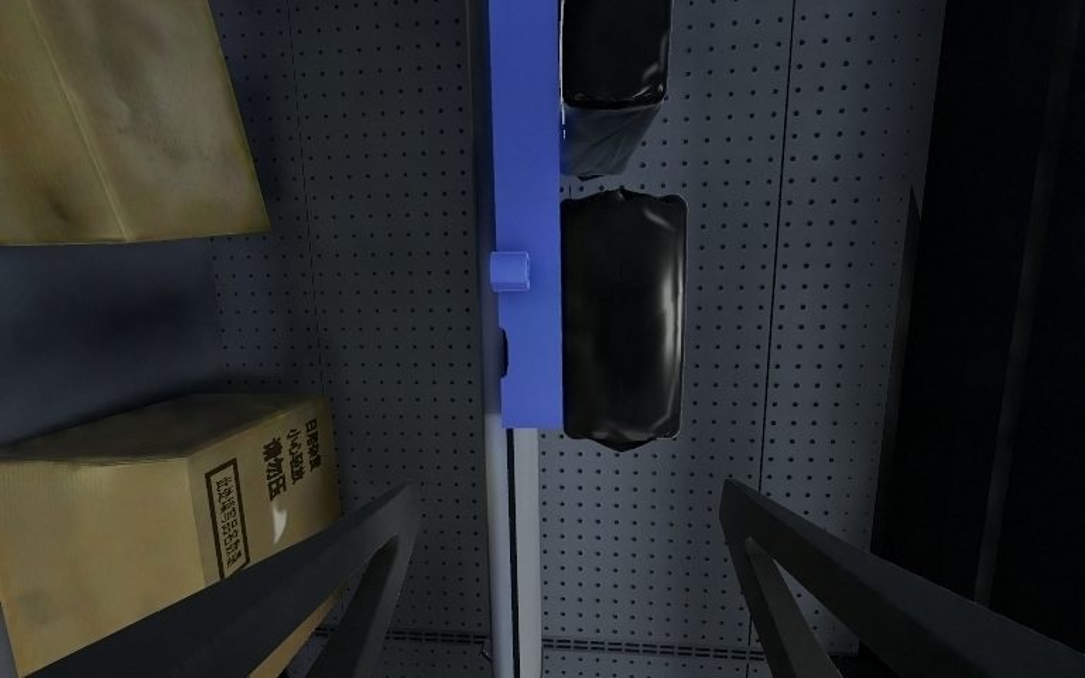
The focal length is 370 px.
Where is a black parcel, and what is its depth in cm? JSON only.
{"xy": [602, 359], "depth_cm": 17.7}
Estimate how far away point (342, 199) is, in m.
0.485
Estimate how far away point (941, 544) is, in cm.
42.0
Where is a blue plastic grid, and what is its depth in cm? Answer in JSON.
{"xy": [529, 391], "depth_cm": 17.9}
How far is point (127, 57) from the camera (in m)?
0.295
